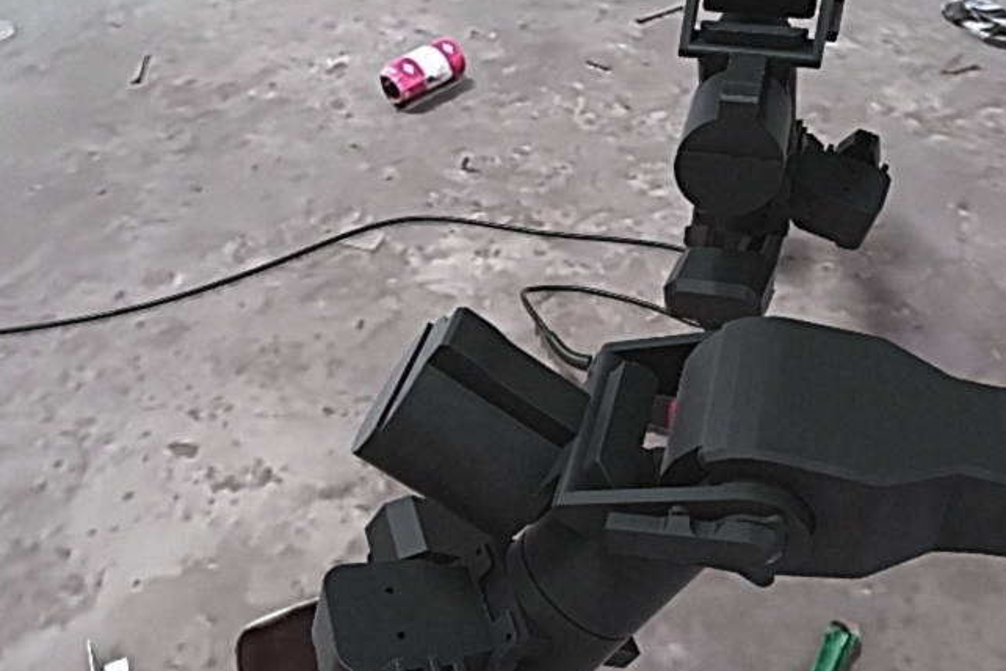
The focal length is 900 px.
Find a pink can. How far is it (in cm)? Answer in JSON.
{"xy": [444, 68], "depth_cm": 115.2}
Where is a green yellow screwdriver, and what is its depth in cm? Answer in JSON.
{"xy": [828, 665], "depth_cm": 59.6}
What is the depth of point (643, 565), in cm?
30.5
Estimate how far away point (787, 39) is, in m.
0.476
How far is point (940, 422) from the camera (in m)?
0.254
